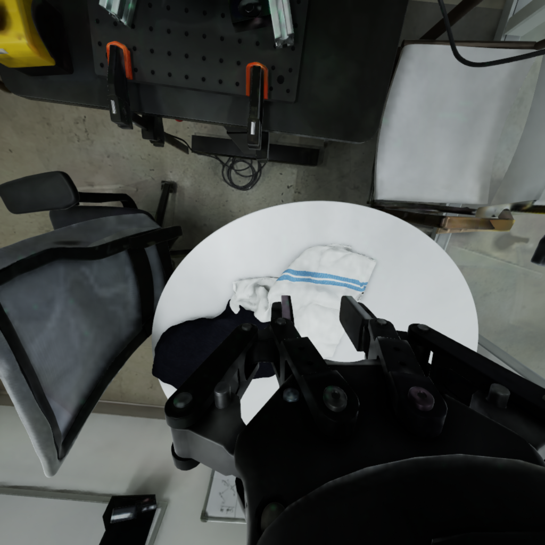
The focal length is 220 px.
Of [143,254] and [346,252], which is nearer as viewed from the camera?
[346,252]

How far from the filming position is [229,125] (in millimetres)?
366

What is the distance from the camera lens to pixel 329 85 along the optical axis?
13.40 inches

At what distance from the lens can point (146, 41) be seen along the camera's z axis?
322 millimetres

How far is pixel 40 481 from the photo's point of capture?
1.20 meters

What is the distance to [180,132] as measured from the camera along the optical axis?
1.08m

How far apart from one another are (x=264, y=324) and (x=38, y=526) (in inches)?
62.70

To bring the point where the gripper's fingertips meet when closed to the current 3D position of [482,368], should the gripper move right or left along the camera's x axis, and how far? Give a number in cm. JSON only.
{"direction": "right", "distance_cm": 5.1}

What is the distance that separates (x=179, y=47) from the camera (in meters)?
0.32

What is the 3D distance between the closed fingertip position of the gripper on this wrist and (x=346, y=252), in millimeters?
376

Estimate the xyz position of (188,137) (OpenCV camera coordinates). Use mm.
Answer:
(-410, -656, 1088)

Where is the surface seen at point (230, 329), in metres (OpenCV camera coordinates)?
(-0.098, 0.133, 0.525)

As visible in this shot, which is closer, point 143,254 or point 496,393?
point 496,393

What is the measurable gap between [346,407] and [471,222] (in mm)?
784

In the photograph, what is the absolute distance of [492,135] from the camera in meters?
0.70

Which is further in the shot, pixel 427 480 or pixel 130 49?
pixel 130 49

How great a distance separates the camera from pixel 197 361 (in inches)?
21.37

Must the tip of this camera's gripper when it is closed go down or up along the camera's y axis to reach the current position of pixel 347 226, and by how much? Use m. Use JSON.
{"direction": "up", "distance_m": 0.130}

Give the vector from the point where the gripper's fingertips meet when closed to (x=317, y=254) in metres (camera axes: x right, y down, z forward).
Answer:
(0.071, -0.067, 0.344)

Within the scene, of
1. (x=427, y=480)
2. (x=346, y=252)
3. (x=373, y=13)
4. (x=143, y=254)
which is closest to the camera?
(x=427, y=480)

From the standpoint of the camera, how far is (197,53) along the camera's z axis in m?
0.33

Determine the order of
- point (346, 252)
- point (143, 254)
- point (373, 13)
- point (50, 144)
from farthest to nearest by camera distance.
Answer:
1. point (50, 144)
2. point (143, 254)
3. point (346, 252)
4. point (373, 13)

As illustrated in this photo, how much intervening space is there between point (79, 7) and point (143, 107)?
5.57 inches

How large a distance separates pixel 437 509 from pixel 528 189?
976 mm

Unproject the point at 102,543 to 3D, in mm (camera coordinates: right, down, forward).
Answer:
(-760, 1213, 1003)

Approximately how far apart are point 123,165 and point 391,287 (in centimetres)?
133.8

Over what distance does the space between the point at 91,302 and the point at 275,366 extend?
2.044 feet
